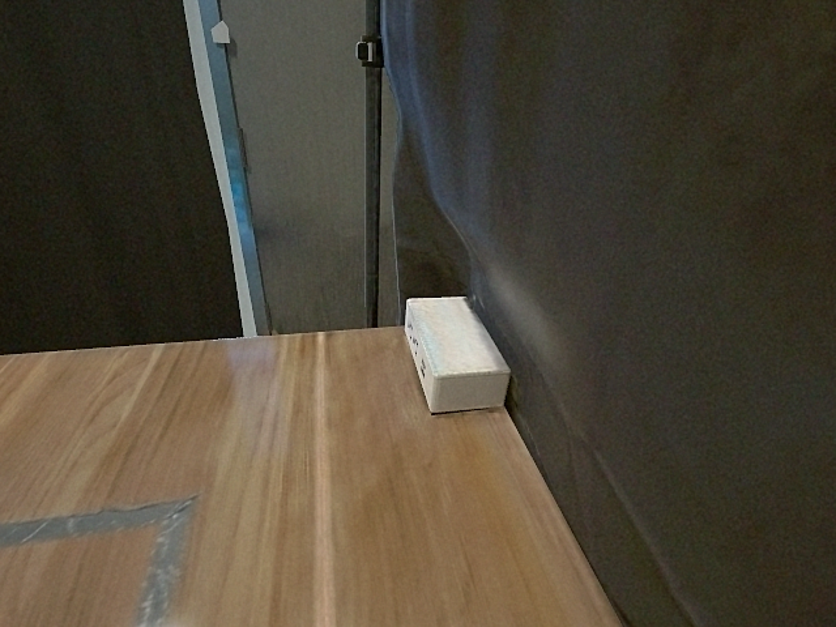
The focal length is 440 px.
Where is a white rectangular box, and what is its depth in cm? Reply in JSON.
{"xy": [433, 335], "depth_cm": 43.4}
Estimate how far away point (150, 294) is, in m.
1.611
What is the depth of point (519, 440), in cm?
38.4
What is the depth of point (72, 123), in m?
1.293
